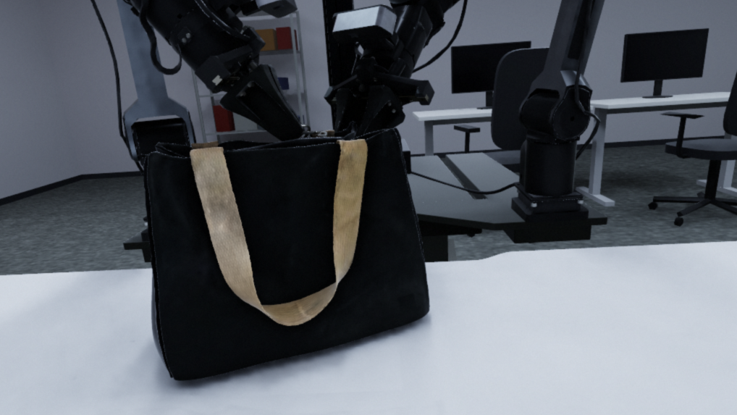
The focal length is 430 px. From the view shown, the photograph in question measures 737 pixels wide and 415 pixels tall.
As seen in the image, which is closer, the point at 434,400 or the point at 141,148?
the point at 434,400

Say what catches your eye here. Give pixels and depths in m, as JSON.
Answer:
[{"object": "black bag", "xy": [278, 221], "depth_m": 0.387}]

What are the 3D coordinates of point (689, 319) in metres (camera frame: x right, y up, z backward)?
(0.303, -0.105, -0.406)

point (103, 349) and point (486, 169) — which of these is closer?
point (103, 349)

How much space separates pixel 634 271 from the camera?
1.670 feet

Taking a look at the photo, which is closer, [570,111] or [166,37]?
[166,37]

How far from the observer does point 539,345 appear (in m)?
0.382

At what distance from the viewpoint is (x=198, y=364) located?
35.5 cm

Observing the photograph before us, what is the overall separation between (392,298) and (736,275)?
399 mm

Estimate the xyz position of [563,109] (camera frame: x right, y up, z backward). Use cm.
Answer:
(27.0, 13.6, -59.5)

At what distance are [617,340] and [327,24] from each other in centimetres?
54.0

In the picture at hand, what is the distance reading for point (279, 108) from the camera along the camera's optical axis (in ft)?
1.351

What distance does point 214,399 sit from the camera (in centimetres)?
34.1

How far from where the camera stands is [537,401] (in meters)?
0.316

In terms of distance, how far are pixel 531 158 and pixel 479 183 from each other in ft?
1.047

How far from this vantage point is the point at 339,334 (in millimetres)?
390

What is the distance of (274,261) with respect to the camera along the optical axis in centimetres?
38.1

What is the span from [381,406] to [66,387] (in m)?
0.273
